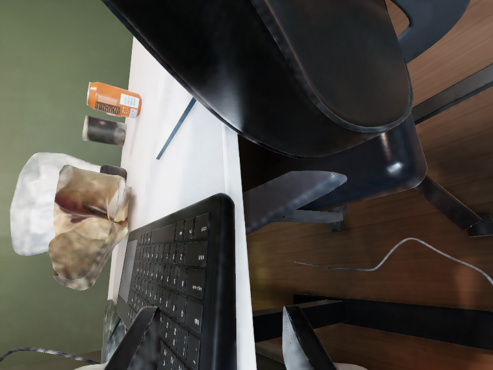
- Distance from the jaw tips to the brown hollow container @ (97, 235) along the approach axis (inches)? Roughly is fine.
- 12 in forward.
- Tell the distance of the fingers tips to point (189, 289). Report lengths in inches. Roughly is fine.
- 3 in from the fingertips.
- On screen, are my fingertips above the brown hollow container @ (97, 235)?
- No.
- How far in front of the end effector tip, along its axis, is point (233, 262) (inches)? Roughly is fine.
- Something like 2 in.
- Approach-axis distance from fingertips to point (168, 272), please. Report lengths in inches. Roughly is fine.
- Point (168, 272) is 4 in ahead.
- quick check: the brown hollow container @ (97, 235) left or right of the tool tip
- My answer: left.
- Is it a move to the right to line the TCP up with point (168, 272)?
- No
